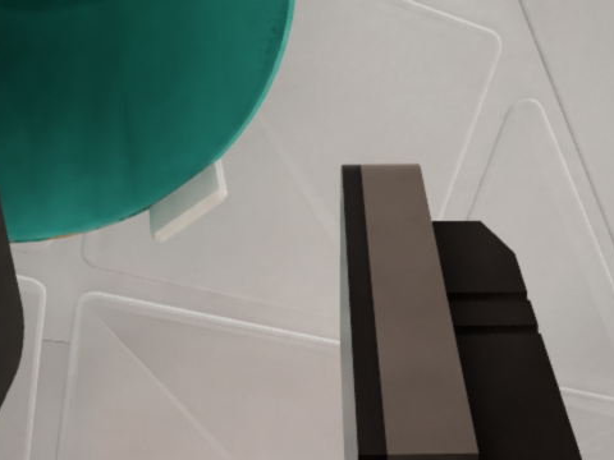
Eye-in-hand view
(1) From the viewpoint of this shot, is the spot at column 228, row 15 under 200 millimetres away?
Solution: yes
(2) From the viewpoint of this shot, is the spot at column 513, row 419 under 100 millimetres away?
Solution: yes
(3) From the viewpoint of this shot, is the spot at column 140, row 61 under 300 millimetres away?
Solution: yes
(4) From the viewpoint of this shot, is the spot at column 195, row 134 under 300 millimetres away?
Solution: yes
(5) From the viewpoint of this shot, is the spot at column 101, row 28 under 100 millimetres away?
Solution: no
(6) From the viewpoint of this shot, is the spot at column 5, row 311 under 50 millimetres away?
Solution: no
